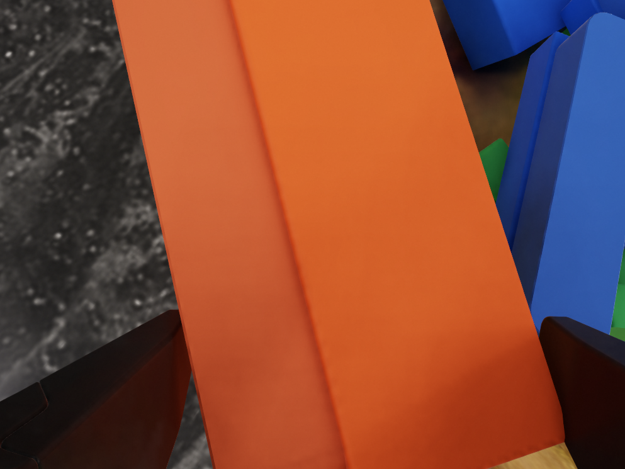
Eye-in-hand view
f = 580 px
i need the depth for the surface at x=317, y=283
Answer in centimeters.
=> 10 centimeters.
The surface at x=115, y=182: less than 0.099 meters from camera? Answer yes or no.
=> No.
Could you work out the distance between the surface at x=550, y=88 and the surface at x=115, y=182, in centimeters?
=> 18 centimeters.
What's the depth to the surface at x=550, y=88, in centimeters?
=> 22 centimeters.
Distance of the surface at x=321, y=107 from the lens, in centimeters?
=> 10 centimeters.
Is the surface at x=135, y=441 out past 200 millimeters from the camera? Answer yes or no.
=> No.
